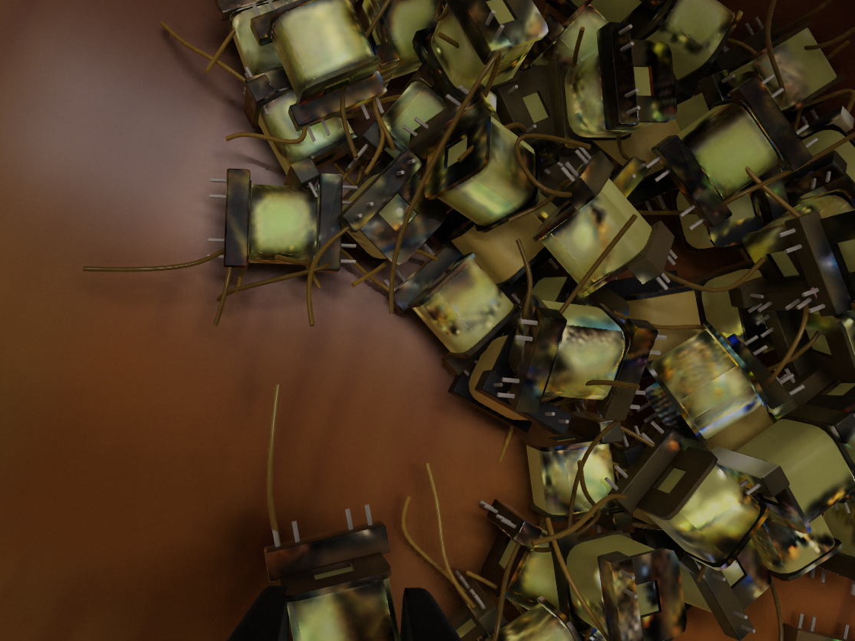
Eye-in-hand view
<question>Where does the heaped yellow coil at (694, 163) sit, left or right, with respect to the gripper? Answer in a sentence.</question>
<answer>The heaped yellow coil at (694, 163) lies to the gripper's right.</answer>
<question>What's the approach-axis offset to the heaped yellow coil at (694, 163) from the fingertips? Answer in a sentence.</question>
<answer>To be level with the heaped yellow coil at (694, 163), the gripper must still advance 50 millimetres.</answer>
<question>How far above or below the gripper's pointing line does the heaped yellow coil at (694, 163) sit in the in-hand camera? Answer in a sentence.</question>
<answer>According to the wrist camera, the heaped yellow coil at (694, 163) sits relative to the claw's center line at 51 millimetres up.</answer>
